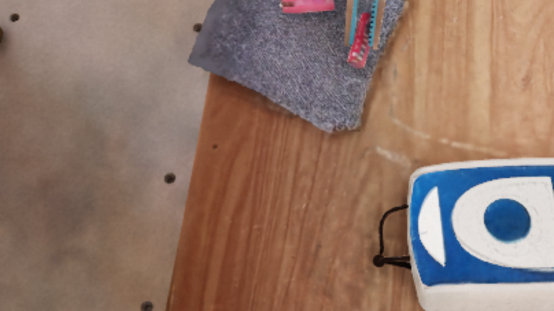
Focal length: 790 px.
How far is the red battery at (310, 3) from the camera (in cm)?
65.8
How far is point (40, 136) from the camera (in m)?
0.90
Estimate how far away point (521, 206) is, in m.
0.56
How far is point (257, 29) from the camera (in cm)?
66.5
